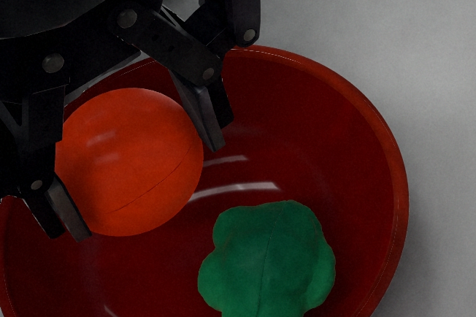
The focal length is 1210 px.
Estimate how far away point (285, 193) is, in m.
0.51
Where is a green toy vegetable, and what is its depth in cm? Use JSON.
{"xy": [247, 263], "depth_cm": 43.0}
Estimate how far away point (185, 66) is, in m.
0.40
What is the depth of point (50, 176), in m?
0.40
